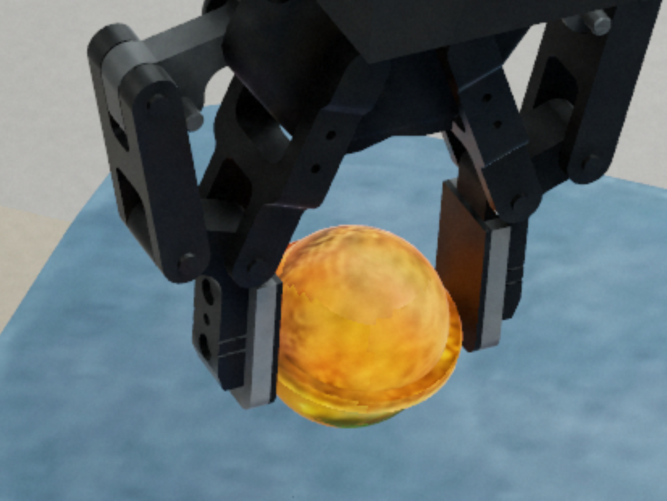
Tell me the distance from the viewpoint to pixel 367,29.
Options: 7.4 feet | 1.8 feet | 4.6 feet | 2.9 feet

4.6 feet

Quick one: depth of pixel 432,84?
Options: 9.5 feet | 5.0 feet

5.0 feet

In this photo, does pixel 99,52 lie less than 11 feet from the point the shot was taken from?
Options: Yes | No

Yes

